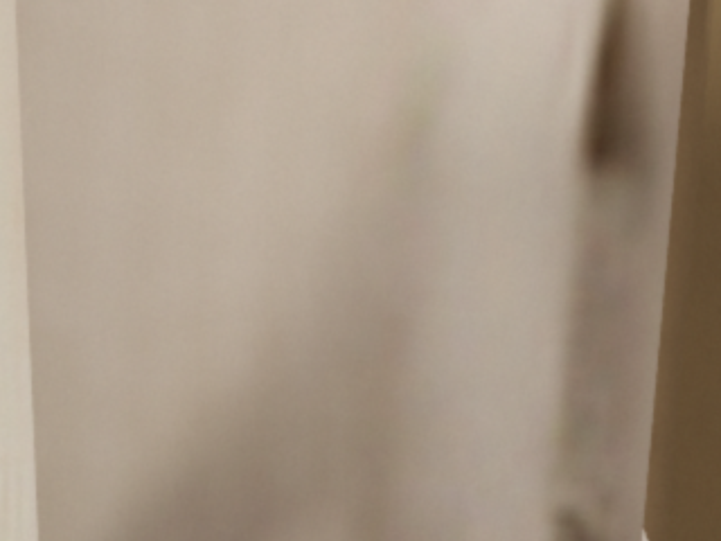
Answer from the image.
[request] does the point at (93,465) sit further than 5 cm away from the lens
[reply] Yes.
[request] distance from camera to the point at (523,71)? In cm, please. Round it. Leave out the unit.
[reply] 10
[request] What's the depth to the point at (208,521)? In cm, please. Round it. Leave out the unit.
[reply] 11
